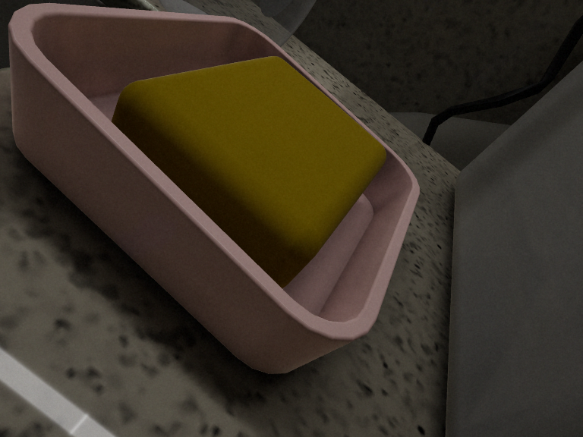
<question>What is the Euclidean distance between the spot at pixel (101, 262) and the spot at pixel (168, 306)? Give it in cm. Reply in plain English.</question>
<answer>About 2.2cm, straight-line.</answer>
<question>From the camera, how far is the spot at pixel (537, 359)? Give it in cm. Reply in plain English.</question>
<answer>Around 11.1cm.</answer>
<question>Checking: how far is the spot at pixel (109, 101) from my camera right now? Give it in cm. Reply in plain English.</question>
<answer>14.6cm or so.</answer>
